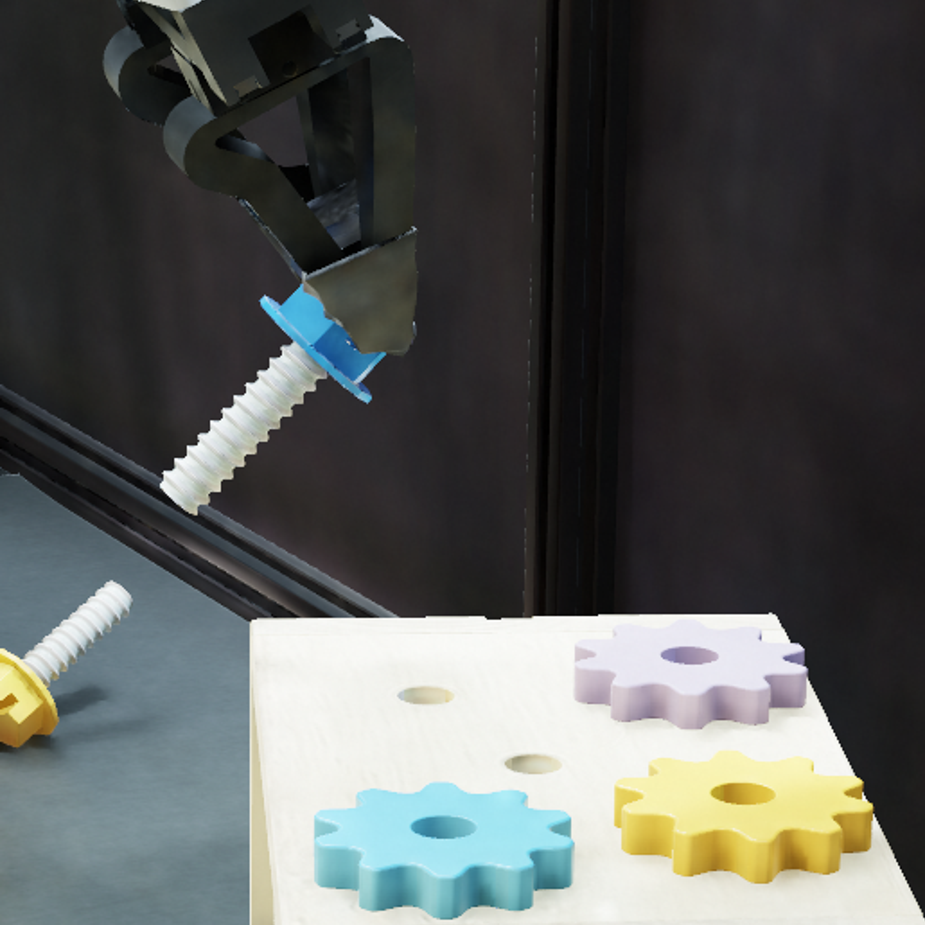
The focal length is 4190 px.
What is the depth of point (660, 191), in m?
1.19
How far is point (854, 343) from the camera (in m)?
1.11
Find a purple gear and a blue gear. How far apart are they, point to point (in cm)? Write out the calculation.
Purple gear: pixel (715, 665), depth ≈ 94.3 cm
Blue gear: pixel (394, 861), depth ≈ 82.1 cm
Difference across the image ≈ 7.5 cm
Depth difference = 94.3 − 82.1 = 12.2 cm
Total distance = √(difference across the image² + depth difference²) = √(7.5² + 12.2²) = 14.3 cm
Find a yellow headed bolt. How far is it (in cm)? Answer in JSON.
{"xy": [22, 676], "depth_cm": 126.7}
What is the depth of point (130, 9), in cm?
94.4
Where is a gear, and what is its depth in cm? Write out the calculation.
Location: (789, 830)
Opposite edges: (614, 803), (872, 829)
Size in pixels = √((872 − 614)² + (829 − 803)²) = 259 px
True size ≈ 5.4 cm
Depth = focal length × true size ÷ size in pixels = 4190 × 5.4 ÷ 259 = 87.4 cm
